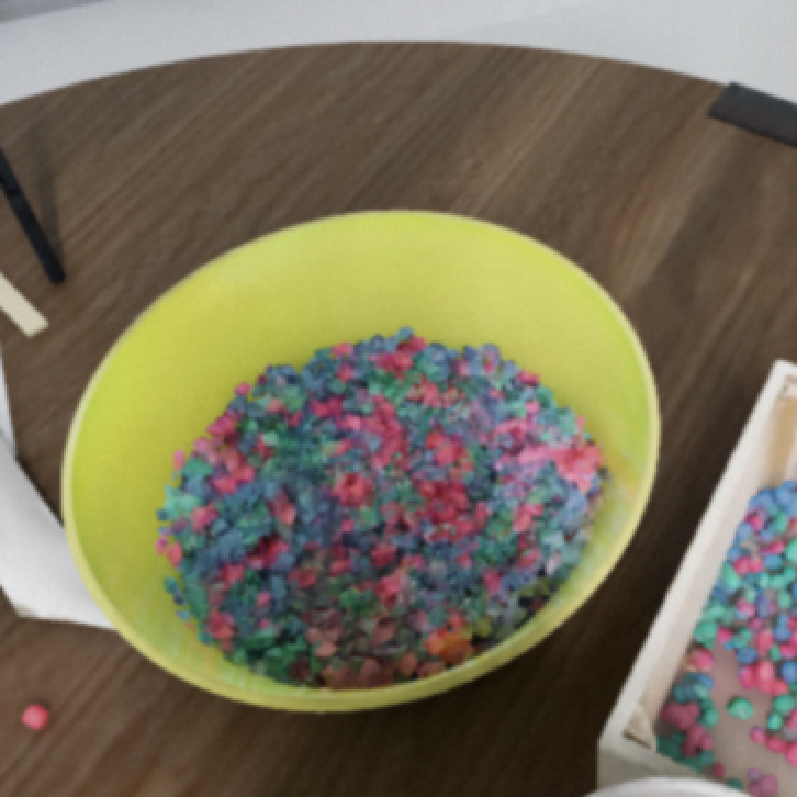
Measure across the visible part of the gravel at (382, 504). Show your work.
Actual size ≈ 13.5 cm
Opposite edges: (233, 665), (513, 364)
Size in pixels = sqrt((513 - 233)^2 + (665 - 364)^2) = 411 px
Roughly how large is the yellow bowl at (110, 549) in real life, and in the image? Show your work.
Actual size ≈ 17.5 cm
Opposite edges: (72, 557), (649, 364)
Size in pixels = sqrt((649 - 72)^2 + (557 - 364)^2) = 608 px
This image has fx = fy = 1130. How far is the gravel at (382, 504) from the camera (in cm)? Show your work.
Distance = focal length * actual size / size in pixels = 1130 * 13.5 / 411 = 37.1 cm
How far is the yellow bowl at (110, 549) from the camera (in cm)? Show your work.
Distance = focal length * actual size / size in pixels = 1130 * 17.5 / 608 = 32.5 cm
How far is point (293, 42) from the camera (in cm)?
89.4
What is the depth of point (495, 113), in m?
0.529
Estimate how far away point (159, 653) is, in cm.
29.1
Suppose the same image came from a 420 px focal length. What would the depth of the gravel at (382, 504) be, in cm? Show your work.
Distance = focal length * actual size / size in pixels = 420 * 13.5 / 411 = 13.8 cm
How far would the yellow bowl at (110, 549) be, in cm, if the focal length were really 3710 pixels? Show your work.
Distance = focal length * actual size / size in pixels = 3710 * 17.5 / 608 = 106.8 cm
